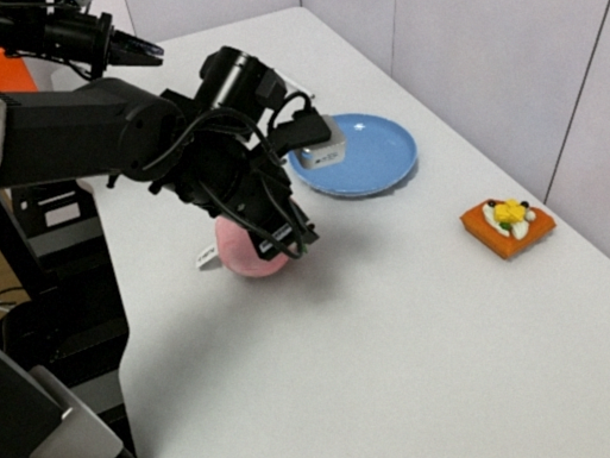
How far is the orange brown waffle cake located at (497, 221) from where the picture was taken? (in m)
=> About 0.695 metres
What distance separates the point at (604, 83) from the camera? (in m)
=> About 0.616 metres
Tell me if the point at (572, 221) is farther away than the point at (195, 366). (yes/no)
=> Yes
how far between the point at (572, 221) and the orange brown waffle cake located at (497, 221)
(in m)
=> About 0.125 metres
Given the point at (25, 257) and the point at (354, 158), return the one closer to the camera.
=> The point at (25, 257)
